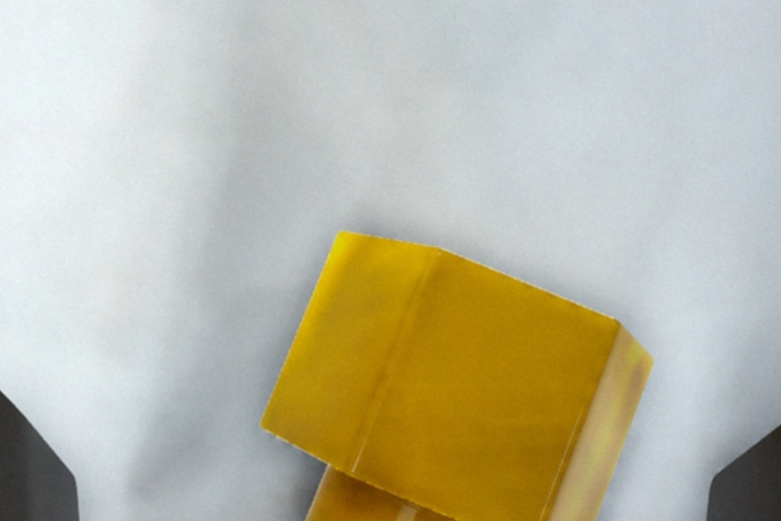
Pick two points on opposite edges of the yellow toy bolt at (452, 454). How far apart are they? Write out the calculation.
Actual size ≈ 2.8 cm
Endpoints: (274, 389), (599, 509)
Size in the image = √((599 - 274)² + (509 - 389)²) = 346 px
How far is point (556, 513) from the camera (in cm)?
8.3
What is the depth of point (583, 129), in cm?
11.0
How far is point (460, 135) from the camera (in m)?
0.110
